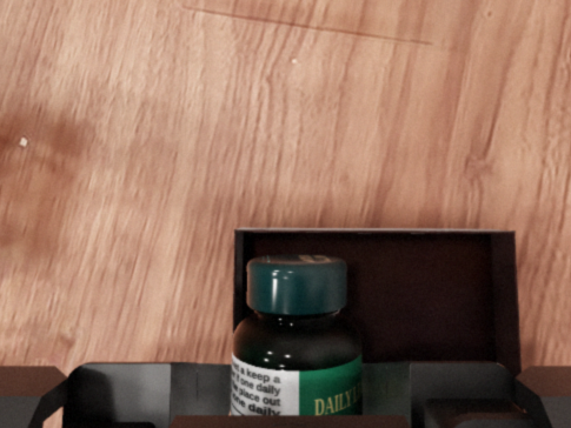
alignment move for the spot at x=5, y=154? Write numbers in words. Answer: fifteen centimetres left, ten centimetres up
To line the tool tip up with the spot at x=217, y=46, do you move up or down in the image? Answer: up
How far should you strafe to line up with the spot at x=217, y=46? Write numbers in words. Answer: four centimetres left
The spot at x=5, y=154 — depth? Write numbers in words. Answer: twenty-one centimetres
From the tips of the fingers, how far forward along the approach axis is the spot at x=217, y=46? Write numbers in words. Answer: two centimetres
